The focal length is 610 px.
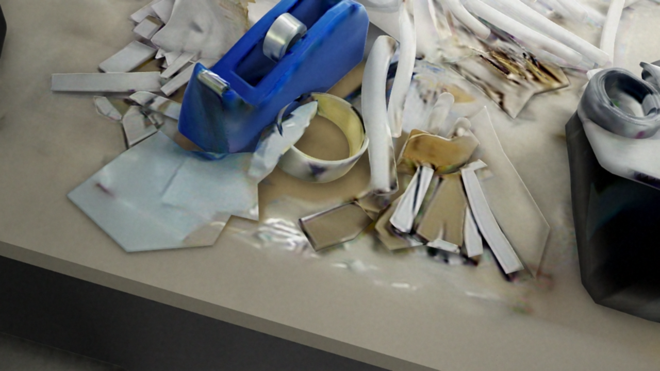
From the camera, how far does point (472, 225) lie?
60.5cm

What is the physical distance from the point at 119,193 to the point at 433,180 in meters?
0.311

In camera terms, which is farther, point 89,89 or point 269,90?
point 89,89

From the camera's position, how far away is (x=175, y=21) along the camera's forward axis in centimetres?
66.5

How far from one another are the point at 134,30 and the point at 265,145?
0.216 m

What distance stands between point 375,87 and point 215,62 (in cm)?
17.7

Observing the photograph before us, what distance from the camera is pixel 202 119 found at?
57.6 cm

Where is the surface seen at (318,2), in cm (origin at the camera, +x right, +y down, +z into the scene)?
(-1.3, -19.7, 65.5)

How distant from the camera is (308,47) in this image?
0.597m

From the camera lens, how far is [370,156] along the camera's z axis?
0.605 m

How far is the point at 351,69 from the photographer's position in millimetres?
706

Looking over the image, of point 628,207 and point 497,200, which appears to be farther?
point 497,200

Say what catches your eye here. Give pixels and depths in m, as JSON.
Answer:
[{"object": "thick white tube", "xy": [384, 56], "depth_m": 0.651}, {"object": "light grey strip", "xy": [66, 80], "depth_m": 0.625}, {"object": "pale blue plastic sheet", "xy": [138, 212], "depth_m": 0.561}, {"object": "long white strip", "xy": [489, 223], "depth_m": 0.608}]

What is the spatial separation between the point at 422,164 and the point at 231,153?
0.194 meters

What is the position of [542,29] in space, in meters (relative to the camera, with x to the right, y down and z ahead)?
(0.259, -0.190, 0.740)

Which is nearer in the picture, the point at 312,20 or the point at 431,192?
the point at 431,192

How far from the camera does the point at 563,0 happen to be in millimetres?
785

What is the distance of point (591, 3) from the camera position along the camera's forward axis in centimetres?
84.6
